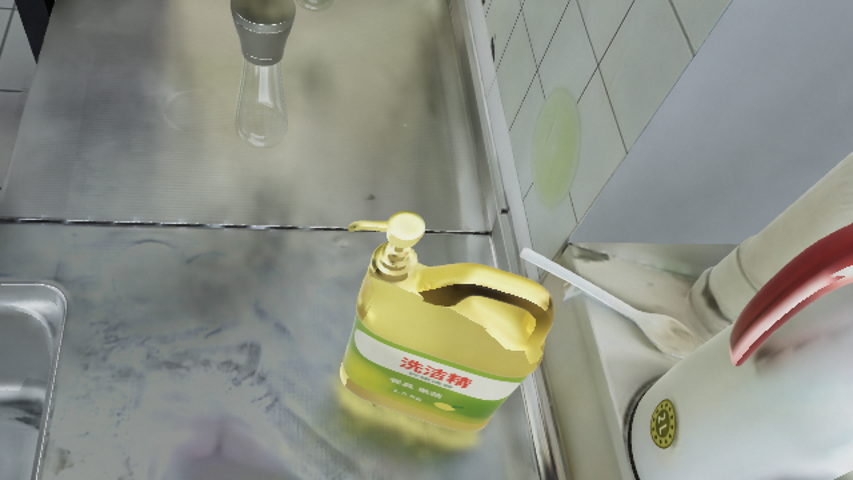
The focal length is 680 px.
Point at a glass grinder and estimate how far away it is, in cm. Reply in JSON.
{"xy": [265, 103], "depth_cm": 76.6}
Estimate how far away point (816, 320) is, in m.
0.370
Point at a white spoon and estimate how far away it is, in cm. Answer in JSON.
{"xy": [671, 332], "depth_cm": 58.7}
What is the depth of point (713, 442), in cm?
43.0
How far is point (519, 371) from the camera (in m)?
0.543
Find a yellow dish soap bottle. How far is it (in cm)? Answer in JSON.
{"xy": [417, 334], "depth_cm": 53.8}
